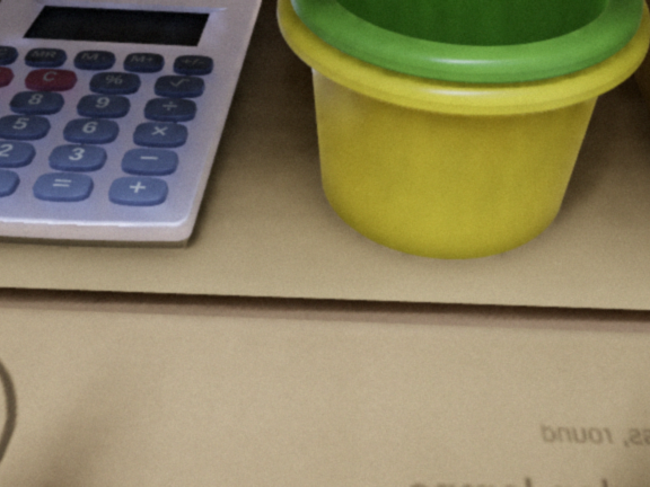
Prompt: How far back from the lens is the surface at (147, 259)?
Options: 0.077 m | 0.132 m
Response: 0.132 m

Prompt: From the viewpoint of this shot, is the surface at (631, 258) under 0.07 m away?
Options: Yes | No
Response: No

Prompt: What's the depth of the surface at (348, 242) in this frame?
Options: 0.135 m | 0.063 m
Response: 0.135 m

Prompt: How far off is the surface at (314, 373) from whoever took this picture?
Options: 0.165 m | 0.117 m
Response: 0.117 m

Prompt: How far back from the lens is the surface at (337, 277)?
Options: 0.129 m | 0.254 m
Response: 0.129 m

Prompt: The surface at (477, 377) is how far from the surface at (337, 277)?
Options: 0.027 m | 0.014 m
Response: 0.027 m

Prompt: Please report the distance between the lens and the surface at (477, 377).
Options: 0.428 m | 0.180 m | 0.277 m | 0.116 m
Response: 0.116 m

Prompt: What's the straight distance from the surface at (111, 370) over to the surface at (314, 373)?
Options: 0.053 m | 0.028 m | 0.099 m | 0.184 m
Response: 0.028 m

